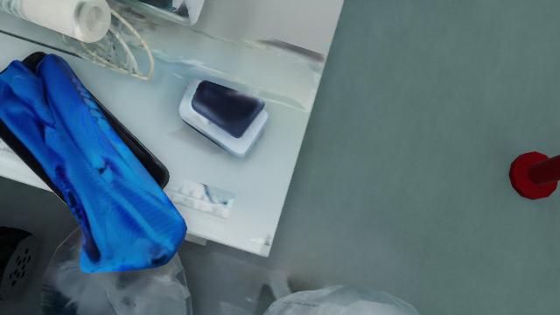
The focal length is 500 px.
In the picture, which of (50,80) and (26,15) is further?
(50,80)

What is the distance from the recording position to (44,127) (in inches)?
15.46

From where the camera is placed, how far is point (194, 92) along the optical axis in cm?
42.6

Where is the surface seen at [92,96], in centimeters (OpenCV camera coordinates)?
(-16.2, -5.2, 43.0)

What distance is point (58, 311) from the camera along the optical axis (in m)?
0.94

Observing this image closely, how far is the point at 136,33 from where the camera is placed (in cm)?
39.4

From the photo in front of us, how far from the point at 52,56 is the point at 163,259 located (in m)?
0.19

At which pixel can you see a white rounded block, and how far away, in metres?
(214, 134), 0.421 metres

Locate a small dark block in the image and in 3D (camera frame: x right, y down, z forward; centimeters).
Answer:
(226, 115), at (-4.5, -3.5, 41.5)

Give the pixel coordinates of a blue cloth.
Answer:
(132, 205)

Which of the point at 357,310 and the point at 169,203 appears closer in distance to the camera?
the point at 169,203

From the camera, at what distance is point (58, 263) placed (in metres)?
0.95

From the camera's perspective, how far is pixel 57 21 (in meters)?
0.35

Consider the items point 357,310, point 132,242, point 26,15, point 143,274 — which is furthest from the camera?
point 143,274

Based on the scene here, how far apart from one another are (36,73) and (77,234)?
24.81 inches

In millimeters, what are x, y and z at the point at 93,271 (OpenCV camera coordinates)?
(-154, 94, 411)

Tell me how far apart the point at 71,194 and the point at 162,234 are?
80 mm

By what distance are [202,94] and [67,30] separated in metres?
0.11

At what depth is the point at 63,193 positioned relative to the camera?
1.310 feet

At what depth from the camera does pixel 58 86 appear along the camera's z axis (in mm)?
398
